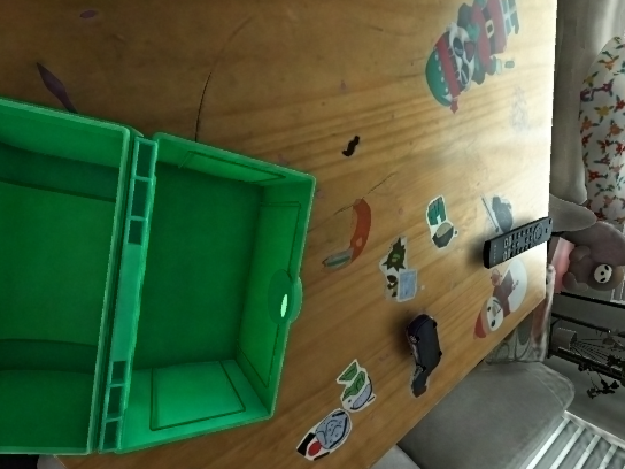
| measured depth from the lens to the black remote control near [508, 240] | 0.366 m. |
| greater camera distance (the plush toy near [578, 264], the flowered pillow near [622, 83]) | The plush toy. |
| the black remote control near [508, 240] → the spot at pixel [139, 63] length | 0.408 m. |
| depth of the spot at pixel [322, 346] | 0.253 m. |
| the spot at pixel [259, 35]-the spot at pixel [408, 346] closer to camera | The spot at pixel [259, 35]. |
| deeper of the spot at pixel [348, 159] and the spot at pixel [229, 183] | The spot at pixel [348, 159]. |
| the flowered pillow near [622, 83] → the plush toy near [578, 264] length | 0.825 m. |
